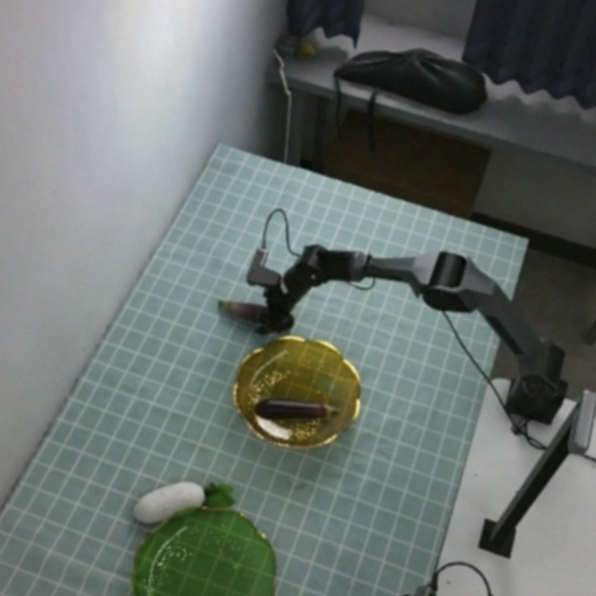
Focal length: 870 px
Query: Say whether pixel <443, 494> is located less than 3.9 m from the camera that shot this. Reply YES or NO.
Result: YES.
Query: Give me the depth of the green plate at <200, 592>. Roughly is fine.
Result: 1.5 m.
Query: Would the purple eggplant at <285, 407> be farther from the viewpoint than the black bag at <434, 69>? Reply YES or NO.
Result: NO.
